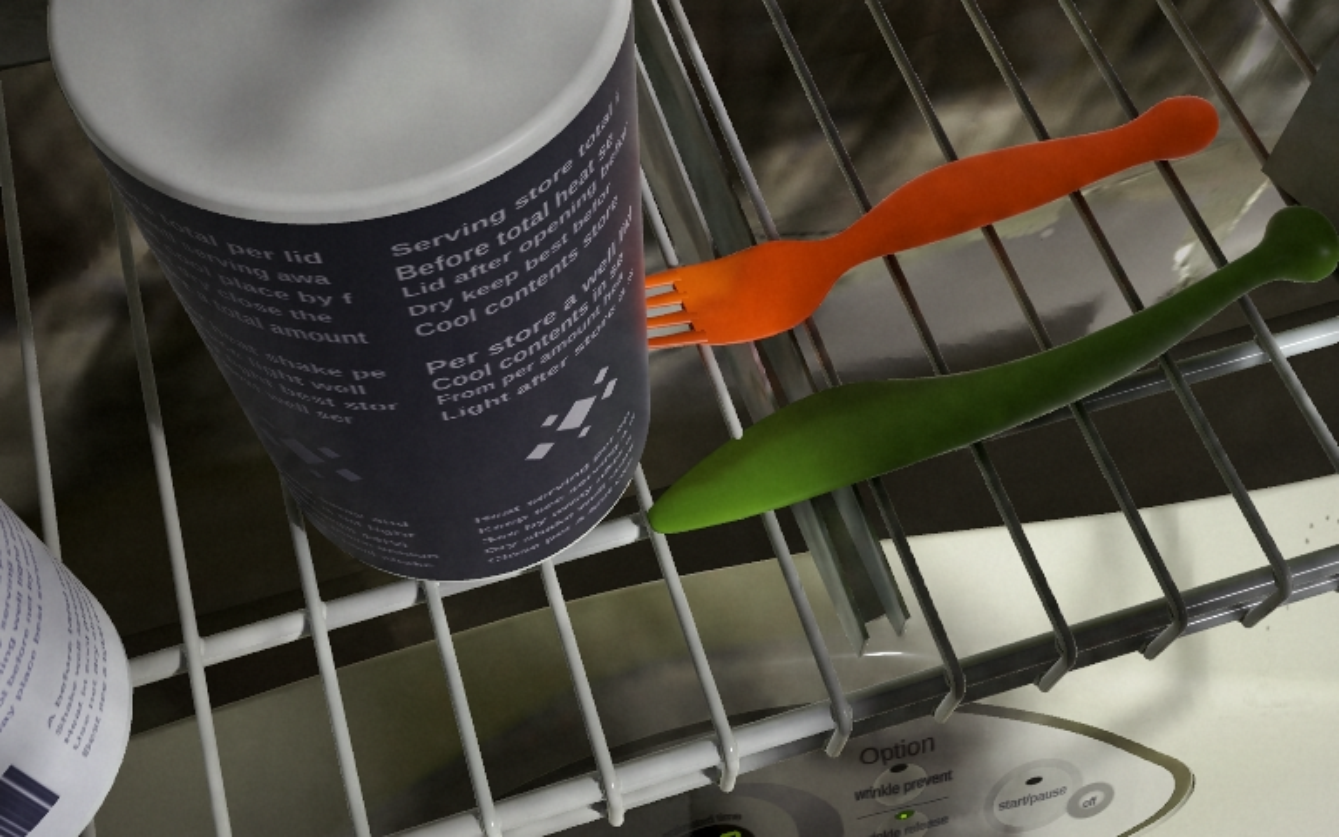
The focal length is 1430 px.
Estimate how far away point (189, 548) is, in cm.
83.9
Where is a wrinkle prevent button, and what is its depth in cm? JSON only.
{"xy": [886, 785], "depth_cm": 48.9}
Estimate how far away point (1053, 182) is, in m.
0.34
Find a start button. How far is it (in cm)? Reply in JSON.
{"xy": [1050, 790], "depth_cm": 50.9}
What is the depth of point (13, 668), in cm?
23.8
